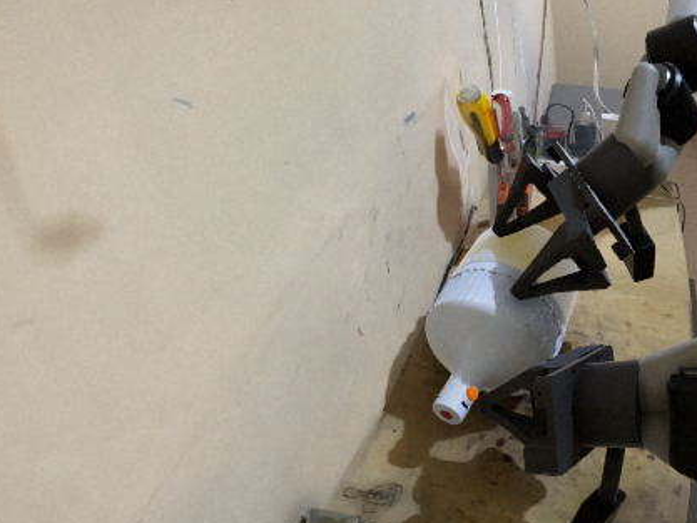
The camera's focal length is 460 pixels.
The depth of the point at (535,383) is 26.1 centimeters.
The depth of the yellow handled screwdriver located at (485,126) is 46.3 centimeters.
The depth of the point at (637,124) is 29.2 centimeters.
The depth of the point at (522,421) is 32.3 centimeters.
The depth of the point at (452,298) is 39.2 centimeters.
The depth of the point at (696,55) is 27.6 centimeters.
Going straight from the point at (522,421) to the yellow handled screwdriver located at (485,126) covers 29.8 centimeters.
